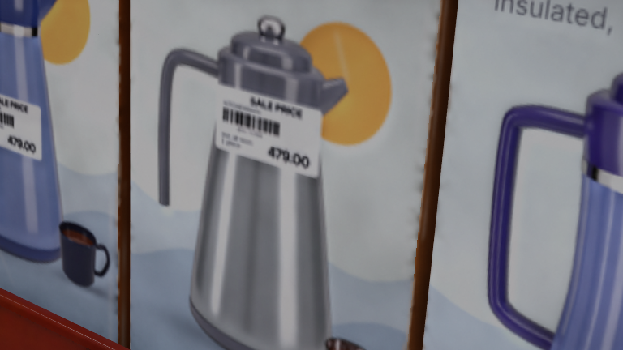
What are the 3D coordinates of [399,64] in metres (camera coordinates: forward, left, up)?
(0.355, -0.029, 0.036)

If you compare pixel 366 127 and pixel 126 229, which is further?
pixel 126 229

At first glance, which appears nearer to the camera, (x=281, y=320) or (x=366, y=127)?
(x=366, y=127)

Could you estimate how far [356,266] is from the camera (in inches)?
15.17

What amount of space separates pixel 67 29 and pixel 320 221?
5.72 inches

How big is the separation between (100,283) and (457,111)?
205 millimetres

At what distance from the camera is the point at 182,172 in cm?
42.9

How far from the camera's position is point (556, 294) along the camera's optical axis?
33.9 centimetres

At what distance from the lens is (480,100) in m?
0.339

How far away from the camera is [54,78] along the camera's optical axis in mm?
465

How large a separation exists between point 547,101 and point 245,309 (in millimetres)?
157

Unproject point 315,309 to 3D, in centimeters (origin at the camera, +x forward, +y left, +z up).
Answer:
(40.2, -0.1, -5.0)

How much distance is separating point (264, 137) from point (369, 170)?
47mm

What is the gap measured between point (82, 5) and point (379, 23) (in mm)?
148

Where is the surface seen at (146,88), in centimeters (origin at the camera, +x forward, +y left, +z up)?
(43.1, 6.6, 3.4)

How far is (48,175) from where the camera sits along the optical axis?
0.483m

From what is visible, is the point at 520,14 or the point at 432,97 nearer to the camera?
the point at 520,14

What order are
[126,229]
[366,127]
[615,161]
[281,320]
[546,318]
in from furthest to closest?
[126,229]
[281,320]
[366,127]
[546,318]
[615,161]

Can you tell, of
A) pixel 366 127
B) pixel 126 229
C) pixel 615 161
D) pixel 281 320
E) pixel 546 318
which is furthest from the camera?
pixel 126 229

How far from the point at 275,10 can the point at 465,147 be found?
87 millimetres

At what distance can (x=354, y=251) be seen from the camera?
38.4cm

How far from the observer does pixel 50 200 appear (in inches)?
19.14

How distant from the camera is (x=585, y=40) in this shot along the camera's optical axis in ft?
1.030
